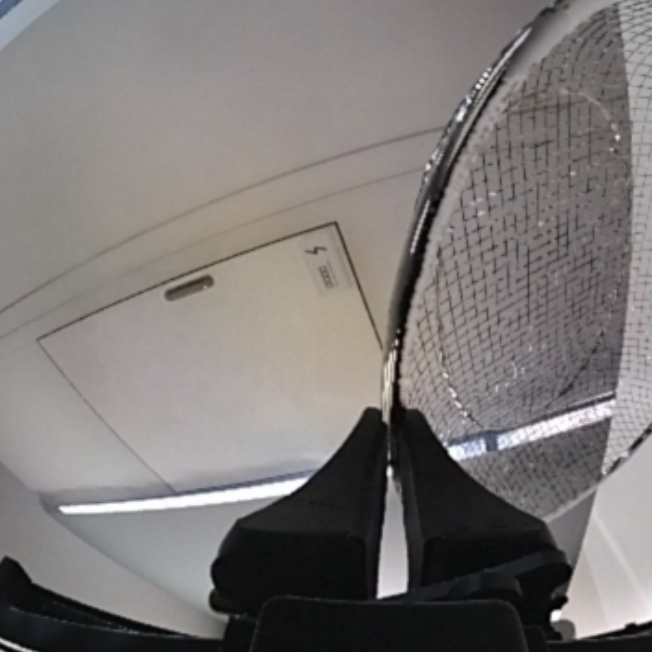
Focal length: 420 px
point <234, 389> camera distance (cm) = 112.9
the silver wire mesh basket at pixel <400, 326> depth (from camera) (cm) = 8.8
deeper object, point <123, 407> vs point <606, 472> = point <123, 407>
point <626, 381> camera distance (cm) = 45.2
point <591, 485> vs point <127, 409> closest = point <591, 485>
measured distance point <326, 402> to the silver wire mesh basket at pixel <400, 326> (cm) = 107.3
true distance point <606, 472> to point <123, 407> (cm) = 128.8
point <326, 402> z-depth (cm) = 114.1
